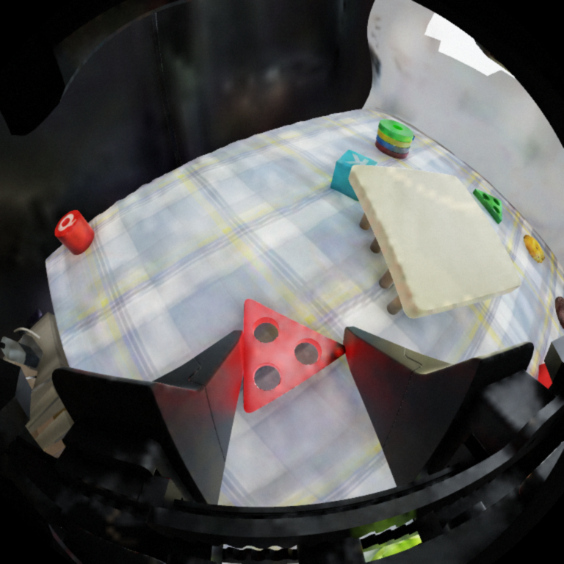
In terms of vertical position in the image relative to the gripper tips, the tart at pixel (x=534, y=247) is further up.
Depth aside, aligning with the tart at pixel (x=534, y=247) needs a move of 32.0 cm to the right and 4.6 cm up.
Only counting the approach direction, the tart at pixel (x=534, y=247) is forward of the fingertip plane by 7.4 cm.
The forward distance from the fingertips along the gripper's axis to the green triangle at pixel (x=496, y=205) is 12.0 cm.
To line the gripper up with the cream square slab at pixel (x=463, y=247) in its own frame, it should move 10.9 cm to the right and 4.3 cm up.
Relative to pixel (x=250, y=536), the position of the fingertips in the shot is higher.
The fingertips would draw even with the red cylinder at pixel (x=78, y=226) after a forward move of 6.7 cm.
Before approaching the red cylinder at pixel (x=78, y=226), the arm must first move 17.0 cm to the left and 5.9 cm up.
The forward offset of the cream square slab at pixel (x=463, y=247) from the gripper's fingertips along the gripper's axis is 1.7 cm.
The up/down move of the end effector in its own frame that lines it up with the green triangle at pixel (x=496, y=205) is 9.1 cm up.
